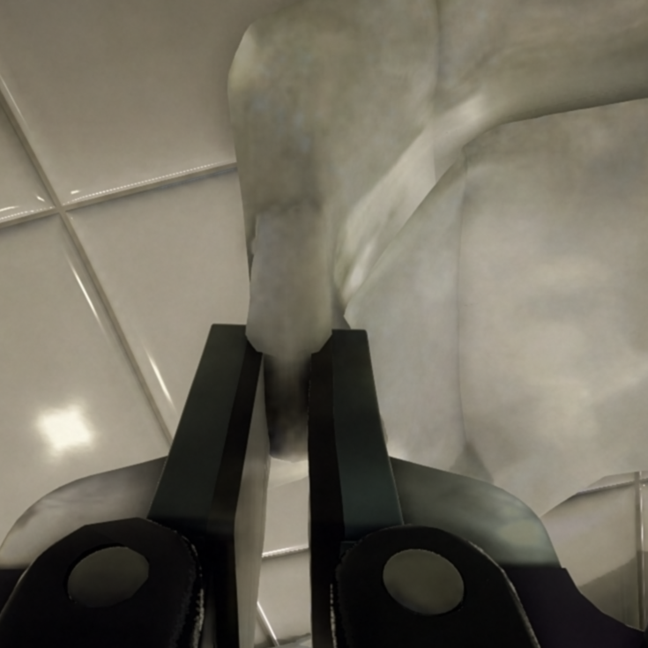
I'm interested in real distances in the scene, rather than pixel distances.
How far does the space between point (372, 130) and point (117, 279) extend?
0.07 m

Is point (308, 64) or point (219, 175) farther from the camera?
point (219, 175)

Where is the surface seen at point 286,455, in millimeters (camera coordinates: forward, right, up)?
(83, -5, -16)

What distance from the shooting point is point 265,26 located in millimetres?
75

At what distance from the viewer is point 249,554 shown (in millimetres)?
62

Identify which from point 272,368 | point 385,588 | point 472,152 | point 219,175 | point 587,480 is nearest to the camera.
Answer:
point 385,588

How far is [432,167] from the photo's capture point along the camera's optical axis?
0.12 metres

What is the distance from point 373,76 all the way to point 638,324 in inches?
2.97

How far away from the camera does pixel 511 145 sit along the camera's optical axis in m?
0.11

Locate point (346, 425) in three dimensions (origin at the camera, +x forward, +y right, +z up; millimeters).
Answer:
(63, 2, -9)

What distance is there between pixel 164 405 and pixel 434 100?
9.3 centimetres

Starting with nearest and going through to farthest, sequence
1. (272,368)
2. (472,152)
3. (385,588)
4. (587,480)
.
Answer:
(385,588) < (272,368) < (472,152) < (587,480)

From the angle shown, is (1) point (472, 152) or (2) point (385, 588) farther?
(1) point (472, 152)

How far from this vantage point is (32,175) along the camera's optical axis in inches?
5.03

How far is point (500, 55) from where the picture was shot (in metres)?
0.11

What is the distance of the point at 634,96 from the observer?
0.12 metres

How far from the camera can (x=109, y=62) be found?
0.12 m

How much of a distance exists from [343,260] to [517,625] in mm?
62

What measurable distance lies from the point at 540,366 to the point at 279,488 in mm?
74

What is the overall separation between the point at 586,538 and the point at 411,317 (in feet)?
0.35

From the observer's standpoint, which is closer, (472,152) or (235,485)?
(235,485)

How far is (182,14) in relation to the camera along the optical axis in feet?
0.37

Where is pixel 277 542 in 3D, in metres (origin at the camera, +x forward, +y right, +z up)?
(0.185, -0.013, -0.059)
